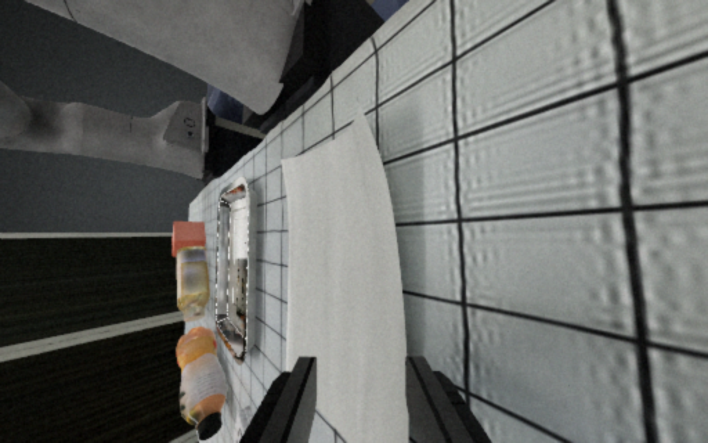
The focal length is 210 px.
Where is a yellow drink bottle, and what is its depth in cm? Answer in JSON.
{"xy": [197, 278], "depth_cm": 50.3}
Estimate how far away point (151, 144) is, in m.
0.492
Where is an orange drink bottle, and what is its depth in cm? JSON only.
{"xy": [203, 360], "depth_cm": 38.2}
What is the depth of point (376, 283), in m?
0.127
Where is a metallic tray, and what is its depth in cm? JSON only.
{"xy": [239, 267], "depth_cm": 34.1}
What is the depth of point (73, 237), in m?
1.044
